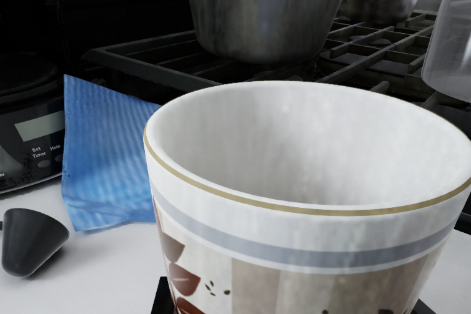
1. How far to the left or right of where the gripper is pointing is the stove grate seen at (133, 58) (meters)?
left 0.109 m
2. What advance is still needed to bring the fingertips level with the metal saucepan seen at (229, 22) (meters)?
0.289 m
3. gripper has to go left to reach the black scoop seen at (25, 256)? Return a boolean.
true
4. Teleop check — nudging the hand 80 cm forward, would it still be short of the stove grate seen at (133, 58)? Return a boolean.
false
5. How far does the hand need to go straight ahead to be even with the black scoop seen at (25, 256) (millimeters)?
46 mm
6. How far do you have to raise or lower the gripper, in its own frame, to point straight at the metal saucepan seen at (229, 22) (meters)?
up 0.146 m
